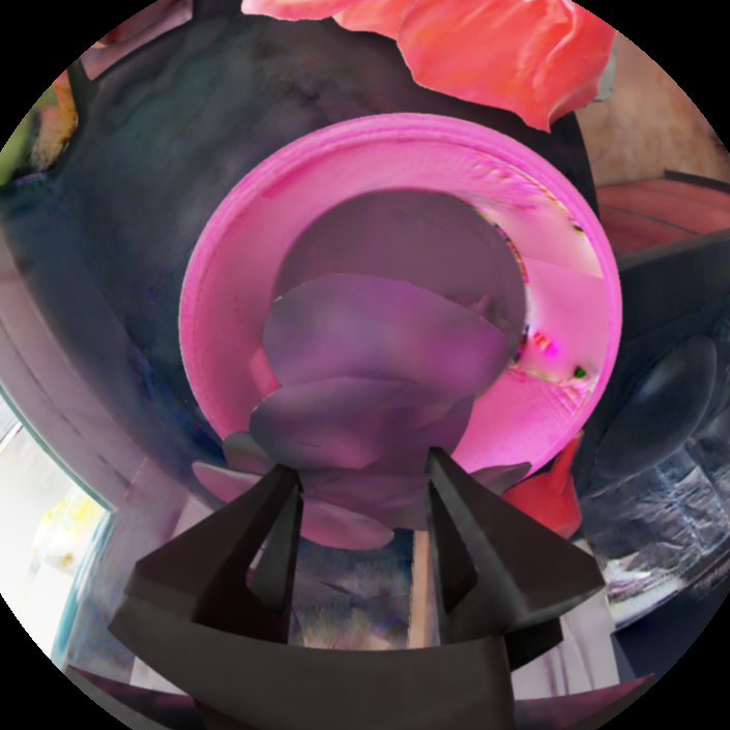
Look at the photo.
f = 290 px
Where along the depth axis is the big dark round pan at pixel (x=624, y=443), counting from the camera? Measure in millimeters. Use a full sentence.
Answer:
As far as I can tell, the big dark round pan at pixel (x=624, y=443) is 348 mm from the camera.
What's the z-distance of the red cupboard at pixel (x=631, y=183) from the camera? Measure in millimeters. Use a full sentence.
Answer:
The camera sees the red cupboard at pixel (x=631, y=183) at a depth of 676 mm.
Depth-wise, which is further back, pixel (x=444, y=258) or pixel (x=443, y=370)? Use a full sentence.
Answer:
Between pixel (x=444, y=258) and pixel (x=443, y=370), the more distant from the lens is pixel (x=444, y=258).
